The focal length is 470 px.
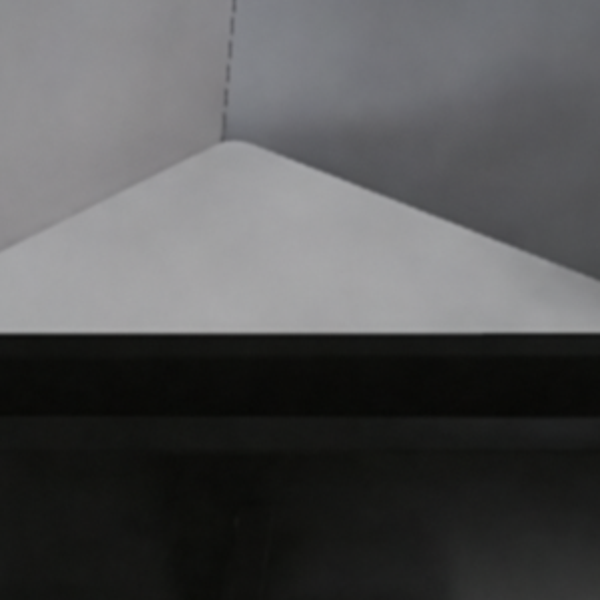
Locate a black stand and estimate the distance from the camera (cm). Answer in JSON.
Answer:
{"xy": [106, 529], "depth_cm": 5.9}

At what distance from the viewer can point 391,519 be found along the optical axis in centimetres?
6.7

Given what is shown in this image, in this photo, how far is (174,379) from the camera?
0.205ft

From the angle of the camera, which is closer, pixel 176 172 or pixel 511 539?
pixel 511 539

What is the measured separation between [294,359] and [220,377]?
0.010 metres

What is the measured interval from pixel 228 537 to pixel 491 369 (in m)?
0.044

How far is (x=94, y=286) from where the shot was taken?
35.3 cm

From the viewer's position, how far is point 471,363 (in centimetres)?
7.1

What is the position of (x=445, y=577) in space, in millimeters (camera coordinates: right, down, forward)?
(24, 50, 87)

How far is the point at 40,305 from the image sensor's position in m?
0.325

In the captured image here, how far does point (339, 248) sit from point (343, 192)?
3.98 inches

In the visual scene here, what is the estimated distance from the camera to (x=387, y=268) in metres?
0.439

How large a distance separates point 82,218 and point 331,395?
419mm

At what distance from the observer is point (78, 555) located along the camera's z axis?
0.064 meters

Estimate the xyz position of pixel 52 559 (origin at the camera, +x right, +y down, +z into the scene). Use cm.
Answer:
(-4.0, 4.2, 6.4)

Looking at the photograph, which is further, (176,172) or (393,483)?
(176,172)

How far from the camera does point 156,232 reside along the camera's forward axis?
0.423 meters
